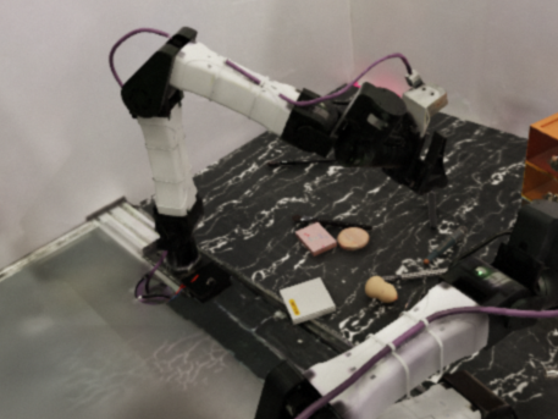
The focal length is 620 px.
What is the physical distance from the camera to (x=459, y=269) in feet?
2.052

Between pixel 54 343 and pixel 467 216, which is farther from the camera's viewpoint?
pixel 467 216

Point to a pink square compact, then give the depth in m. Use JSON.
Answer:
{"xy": [319, 241], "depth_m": 1.185}

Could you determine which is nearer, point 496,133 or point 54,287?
point 54,287

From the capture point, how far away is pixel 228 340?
1.034 metres

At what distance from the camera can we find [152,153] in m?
1.005

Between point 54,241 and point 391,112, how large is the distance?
0.826 m

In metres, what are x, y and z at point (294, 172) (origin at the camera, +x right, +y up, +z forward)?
(0.036, 0.083, 1.405)

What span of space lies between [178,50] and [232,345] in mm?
473

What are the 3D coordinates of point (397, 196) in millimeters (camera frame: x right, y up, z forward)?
(246, 28, 1285)

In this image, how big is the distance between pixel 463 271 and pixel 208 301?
592mm

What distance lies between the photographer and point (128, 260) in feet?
4.059

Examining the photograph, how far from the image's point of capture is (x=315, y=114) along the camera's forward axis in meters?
0.876

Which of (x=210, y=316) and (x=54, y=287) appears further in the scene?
(x=54, y=287)

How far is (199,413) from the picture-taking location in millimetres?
929

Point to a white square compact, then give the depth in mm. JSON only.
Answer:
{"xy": [313, 298], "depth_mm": 1065}

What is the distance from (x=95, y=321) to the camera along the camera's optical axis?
1114mm

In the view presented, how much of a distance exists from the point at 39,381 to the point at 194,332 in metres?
0.257

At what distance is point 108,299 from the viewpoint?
1155mm
